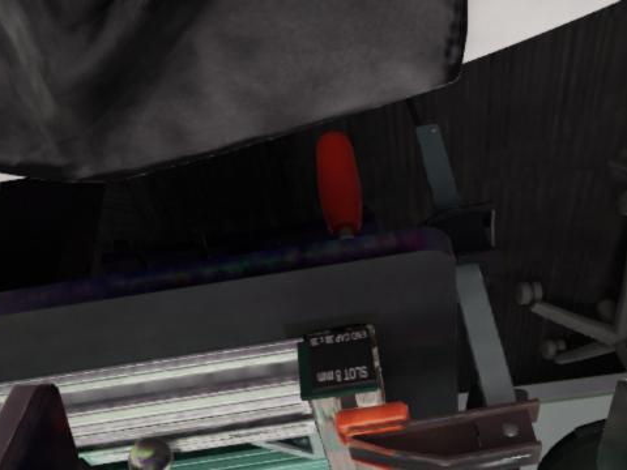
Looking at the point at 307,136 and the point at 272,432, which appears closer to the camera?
the point at 272,432

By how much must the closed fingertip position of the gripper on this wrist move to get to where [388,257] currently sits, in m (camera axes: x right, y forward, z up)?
(0.031, 0.218, 0.012)

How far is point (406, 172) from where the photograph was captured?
1.473 m

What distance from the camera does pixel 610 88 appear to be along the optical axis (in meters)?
1.338

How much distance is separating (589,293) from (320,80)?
165.6 centimetres

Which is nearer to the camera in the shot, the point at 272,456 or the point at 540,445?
the point at 540,445

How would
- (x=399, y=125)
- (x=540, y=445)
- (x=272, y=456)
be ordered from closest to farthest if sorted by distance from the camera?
(x=540, y=445) → (x=272, y=456) → (x=399, y=125)

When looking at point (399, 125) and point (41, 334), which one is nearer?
point (41, 334)

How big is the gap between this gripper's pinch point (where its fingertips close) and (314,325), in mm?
257

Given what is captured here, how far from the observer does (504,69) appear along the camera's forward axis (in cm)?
129.1

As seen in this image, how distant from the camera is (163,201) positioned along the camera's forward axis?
1.490 m

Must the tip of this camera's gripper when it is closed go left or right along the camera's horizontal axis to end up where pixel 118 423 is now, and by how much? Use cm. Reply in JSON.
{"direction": "left", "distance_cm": 10.3}

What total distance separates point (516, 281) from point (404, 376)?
4.702 ft

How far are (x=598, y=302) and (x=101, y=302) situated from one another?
69.33 inches

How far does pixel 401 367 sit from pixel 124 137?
0.203m

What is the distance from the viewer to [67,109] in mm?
372

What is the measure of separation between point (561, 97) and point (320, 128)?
1.503ft

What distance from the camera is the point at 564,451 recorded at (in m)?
1.571

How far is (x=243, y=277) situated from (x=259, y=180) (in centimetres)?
112.4

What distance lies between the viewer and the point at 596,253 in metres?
1.724

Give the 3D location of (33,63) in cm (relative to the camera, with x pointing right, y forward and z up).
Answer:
(-13.4, 35.1, 8.2)

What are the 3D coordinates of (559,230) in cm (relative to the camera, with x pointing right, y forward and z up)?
(56.8, 164.7, 1.1)

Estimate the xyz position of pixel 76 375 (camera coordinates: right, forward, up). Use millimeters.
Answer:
(-127, 393, -75)

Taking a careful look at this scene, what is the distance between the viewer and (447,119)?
137.2 centimetres

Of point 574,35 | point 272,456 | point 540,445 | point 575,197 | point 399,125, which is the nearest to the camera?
point 540,445

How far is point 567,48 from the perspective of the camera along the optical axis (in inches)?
49.81

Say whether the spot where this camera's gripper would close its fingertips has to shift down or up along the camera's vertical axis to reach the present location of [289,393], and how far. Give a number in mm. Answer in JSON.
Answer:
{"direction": "down", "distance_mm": 57}
